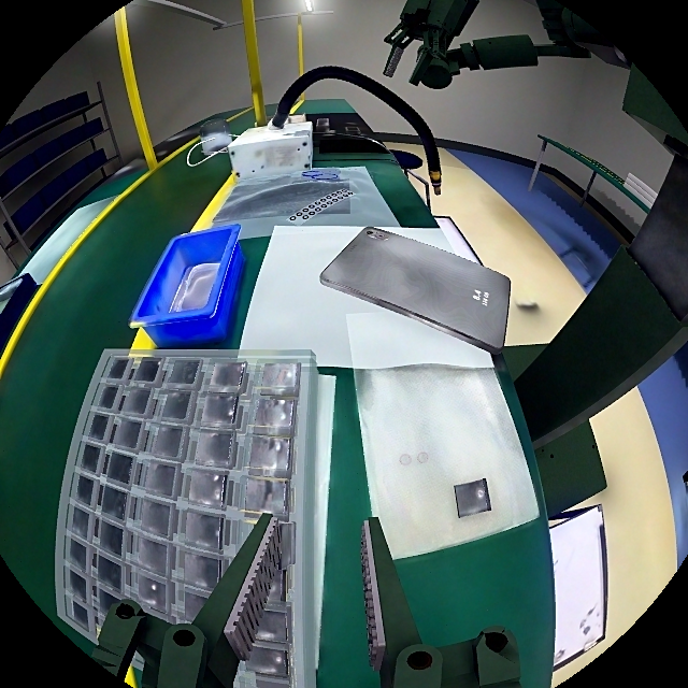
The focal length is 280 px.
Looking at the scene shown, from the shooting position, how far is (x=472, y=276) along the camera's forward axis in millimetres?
296

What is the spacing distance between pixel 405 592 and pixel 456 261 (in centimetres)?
34.0

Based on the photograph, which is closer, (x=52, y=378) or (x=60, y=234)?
(x=52, y=378)

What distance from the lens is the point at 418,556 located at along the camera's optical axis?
15.2 cm

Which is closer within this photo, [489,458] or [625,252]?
[489,458]

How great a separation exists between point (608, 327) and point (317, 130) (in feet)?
3.360

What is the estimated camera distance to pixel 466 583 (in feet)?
0.445

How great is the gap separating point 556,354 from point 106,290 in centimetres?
76.1

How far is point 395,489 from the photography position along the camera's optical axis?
0.181 metres

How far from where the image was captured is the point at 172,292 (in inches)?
11.46

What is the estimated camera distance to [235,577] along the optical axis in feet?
0.212

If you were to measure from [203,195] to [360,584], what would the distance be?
2.253ft

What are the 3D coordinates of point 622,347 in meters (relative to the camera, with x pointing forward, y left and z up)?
(0.241, -0.378, -0.005)

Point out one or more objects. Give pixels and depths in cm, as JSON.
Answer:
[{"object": "white rectangular sheet", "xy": [285, 316], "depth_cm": 26.9}, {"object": "black hose", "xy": [347, 75], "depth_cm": 36.6}, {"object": "gray tablet", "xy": [424, 295], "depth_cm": 27.5}, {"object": "large translucent plastic bag", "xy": [263, 201], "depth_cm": 41.7}, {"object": "blue bin", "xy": [158, 310], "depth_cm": 25.9}]

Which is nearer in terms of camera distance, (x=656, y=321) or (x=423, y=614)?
(x=423, y=614)

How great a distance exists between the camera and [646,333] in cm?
19.8

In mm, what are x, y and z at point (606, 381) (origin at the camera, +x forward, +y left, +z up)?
(271, -379, -54)

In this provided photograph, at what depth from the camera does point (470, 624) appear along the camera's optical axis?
114 mm
